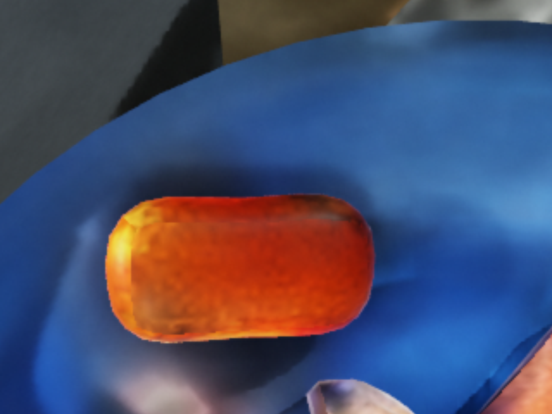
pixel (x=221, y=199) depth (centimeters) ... 18
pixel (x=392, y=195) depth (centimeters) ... 20
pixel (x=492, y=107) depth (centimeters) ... 19
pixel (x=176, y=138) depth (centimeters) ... 19
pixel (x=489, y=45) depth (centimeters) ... 19
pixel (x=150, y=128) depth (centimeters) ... 19
